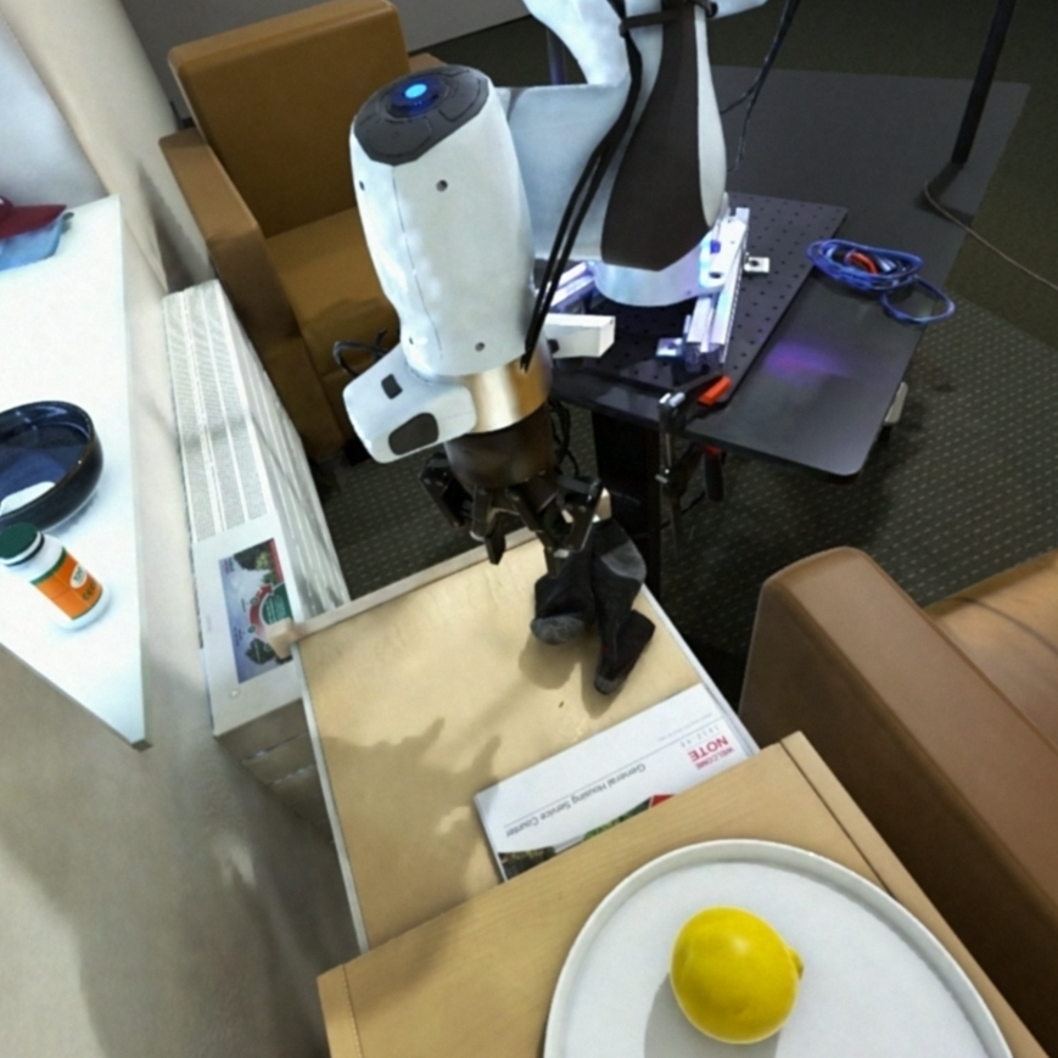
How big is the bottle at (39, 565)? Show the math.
Physical span ~ 11.1 cm
Edge pixels: (4, 530), (93, 619)
Span in pixels = sqrt((93 - 4)**2 + (619 - 530)**2) = 126 px
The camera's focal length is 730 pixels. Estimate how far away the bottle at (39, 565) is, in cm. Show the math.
Depth = focal length * physical span / span in pixels = 730 * 11.1 / 126 = 64.3 cm
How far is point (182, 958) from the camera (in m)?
0.541
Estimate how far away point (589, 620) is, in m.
0.652
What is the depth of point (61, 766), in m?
0.495
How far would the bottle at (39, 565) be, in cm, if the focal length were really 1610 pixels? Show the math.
Depth = focal length * physical span / span in pixels = 1610 * 11.1 / 126 = 141.8 cm
